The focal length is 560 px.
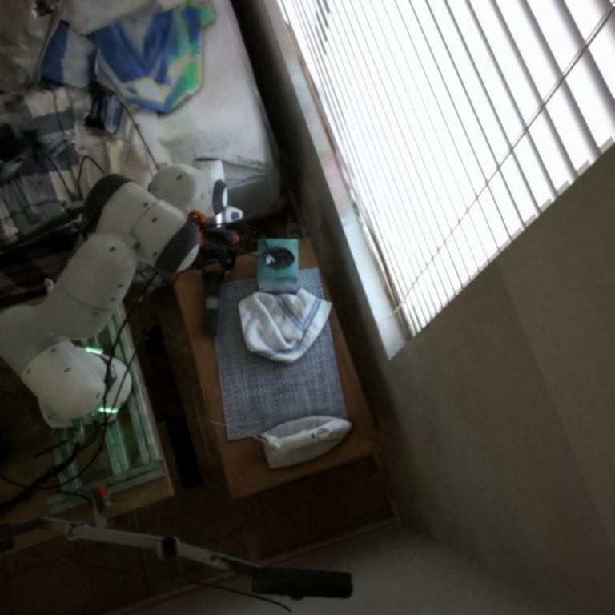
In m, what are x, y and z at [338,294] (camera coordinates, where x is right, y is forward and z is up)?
(0.107, 1.967, 0.046)

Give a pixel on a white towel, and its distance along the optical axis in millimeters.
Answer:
(276, 320), 1590 millimeters

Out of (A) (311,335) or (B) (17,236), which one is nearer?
(B) (17,236)

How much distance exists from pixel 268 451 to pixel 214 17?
1387 millimetres

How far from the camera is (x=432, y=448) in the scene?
129.9 cm

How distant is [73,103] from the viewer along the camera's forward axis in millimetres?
1752

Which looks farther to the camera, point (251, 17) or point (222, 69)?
point (251, 17)

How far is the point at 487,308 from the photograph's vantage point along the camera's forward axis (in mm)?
788

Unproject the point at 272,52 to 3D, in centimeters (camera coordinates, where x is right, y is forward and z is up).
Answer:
(-11.6, 187.7, 84.8)

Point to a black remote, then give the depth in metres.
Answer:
(215, 303), 1.592 metres

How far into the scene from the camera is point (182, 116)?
1750 mm

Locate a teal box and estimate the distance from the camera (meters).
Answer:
(284,269), 1.517 meters

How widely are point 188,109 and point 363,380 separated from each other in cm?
105.7

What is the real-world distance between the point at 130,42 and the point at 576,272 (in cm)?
167.6

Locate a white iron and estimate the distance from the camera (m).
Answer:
[295, 440], 1.406 m

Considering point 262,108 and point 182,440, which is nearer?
point 262,108

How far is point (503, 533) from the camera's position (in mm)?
989

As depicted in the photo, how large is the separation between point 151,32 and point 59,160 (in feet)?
1.679

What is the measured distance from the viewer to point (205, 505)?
2058 millimetres

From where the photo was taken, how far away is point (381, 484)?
2098 millimetres

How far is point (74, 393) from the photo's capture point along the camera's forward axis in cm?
102.5
